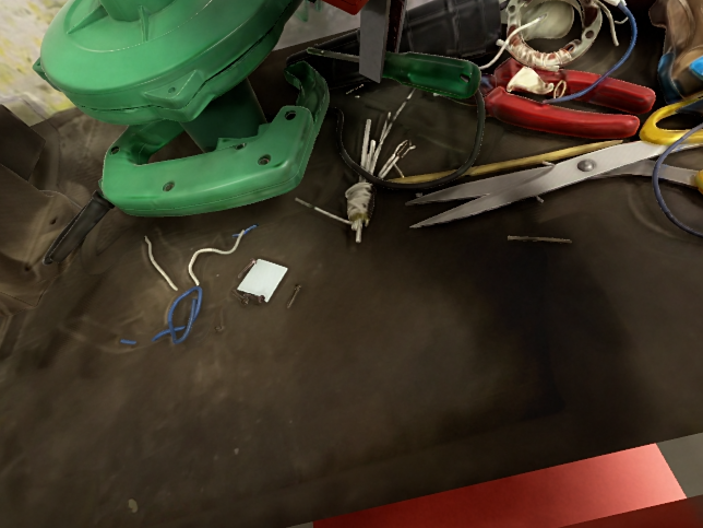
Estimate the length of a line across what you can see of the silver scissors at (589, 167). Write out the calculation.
Actual size ≈ 20.0 cm
Edge pixels: (438, 224), (689, 130)
Apparent size = sqrt((689 - 438)^2 + (224 - 130)^2) = 268 px
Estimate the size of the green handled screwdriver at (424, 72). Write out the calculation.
Actual size ≈ 8.2 cm
Edge pixels: (384, 65), (480, 82)
Apparent size = sqrt((480 - 384)^2 + (82 - 65)^2) = 97 px
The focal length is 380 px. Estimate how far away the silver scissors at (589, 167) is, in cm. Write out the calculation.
Depth = focal length * actual size / apparent size = 380 * 20.0 / 268 = 28.4 cm
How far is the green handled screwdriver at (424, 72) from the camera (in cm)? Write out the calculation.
Depth = focal length * actual size / apparent size = 380 * 8.2 / 97 = 32.1 cm
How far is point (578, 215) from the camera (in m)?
0.291
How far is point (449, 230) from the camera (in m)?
0.313
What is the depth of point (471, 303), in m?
0.277
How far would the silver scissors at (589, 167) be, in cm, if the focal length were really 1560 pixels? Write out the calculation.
Depth = focal length * actual size / apparent size = 1560 * 20.0 / 268 = 116.4 cm
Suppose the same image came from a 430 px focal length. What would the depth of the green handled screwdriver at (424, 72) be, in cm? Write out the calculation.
Depth = focal length * actual size / apparent size = 430 * 8.2 / 97 = 36.4 cm
